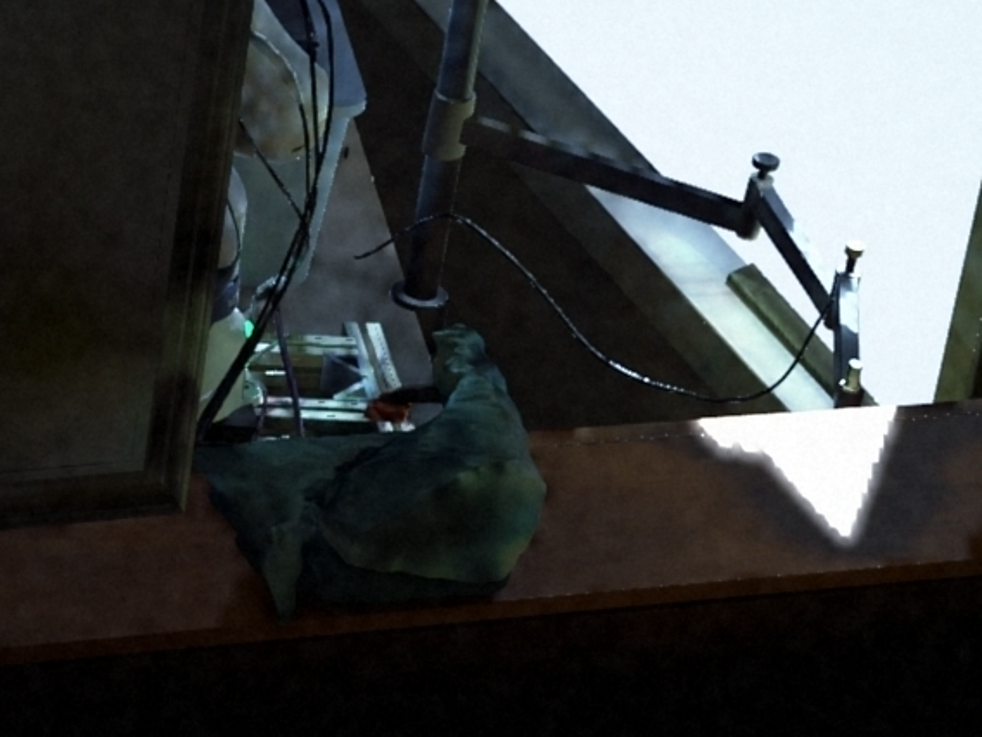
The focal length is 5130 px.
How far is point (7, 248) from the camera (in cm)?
341.3
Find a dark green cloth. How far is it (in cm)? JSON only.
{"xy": [293, 514], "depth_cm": 375.9}
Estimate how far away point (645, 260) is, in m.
5.197
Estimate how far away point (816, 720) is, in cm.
396.5
